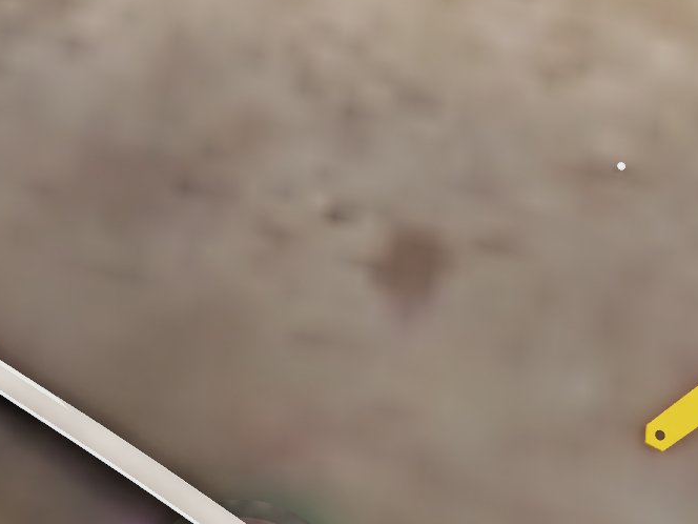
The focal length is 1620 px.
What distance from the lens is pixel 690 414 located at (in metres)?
0.555

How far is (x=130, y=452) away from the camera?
1.642 ft

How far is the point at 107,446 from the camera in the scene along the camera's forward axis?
1.639ft

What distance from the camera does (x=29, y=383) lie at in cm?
50.1

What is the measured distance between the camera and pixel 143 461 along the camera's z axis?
1.642ft
